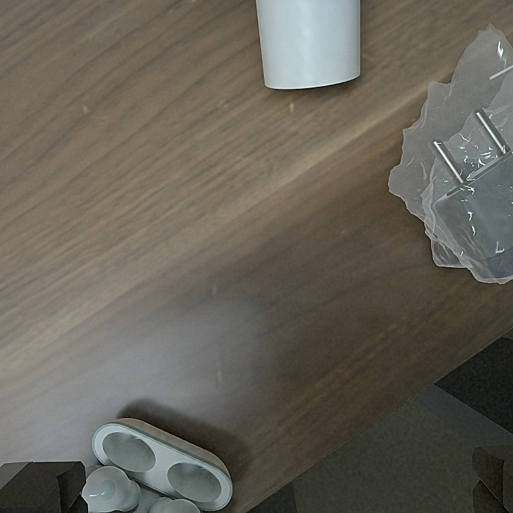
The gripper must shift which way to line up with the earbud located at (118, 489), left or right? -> Left.
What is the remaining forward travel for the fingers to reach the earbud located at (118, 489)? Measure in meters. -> 0.068 meters.
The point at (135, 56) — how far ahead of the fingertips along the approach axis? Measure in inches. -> 4.4 inches.
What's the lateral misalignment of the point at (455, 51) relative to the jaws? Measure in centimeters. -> 8.4 centimeters to the right.
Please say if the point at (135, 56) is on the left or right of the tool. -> Left.
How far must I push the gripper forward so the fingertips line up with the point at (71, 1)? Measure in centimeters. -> 11.5 centimeters.
